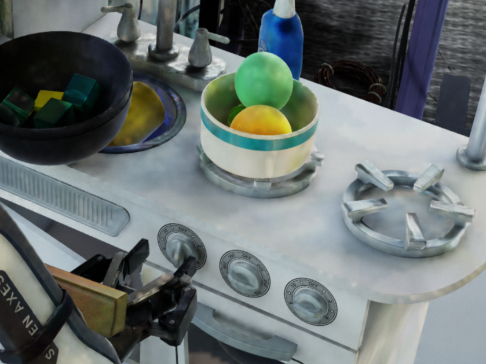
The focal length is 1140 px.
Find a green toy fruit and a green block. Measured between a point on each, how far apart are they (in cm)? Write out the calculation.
Green toy fruit: at (259, 70), depth ≈ 115.8 cm
Green block: at (79, 88), depth ≈ 122.7 cm
Difference in the image plane ≈ 19.5 cm
Depth difference = 122.7 − 115.8 = 6.9 cm
Straight-line distance = √(difference in the image plane² + depth difference²) = √(19.5² + 6.9²) = 20.7 cm
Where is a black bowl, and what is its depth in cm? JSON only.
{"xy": [53, 154], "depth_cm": 114.7}
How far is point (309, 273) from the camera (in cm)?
111.7
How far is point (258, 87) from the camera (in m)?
1.157
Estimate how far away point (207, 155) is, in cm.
118.1
